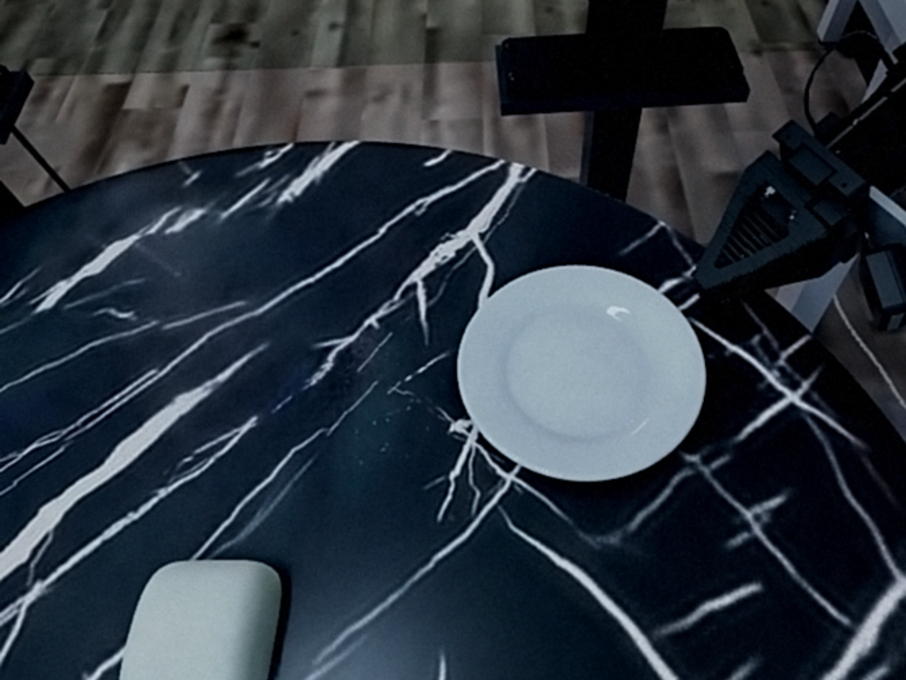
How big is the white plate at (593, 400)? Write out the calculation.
Real span ≈ 15.4 cm
Opposite edges: (457, 373), (706, 373)
Span in the image = 706 - 457 = 249 px
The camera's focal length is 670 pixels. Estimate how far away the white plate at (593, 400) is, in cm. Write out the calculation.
Distance from the camera = focal length × real span / span in the image = 670 × 15.4 / 249 = 41.4 cm
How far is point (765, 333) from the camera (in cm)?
44.7
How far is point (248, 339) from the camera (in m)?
0.448
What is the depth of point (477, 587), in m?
0.363
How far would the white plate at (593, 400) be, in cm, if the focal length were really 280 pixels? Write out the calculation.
Distance from the camera = focal length × real span / span in the image = 280 × 15.4 / 249 = 17.3 cm
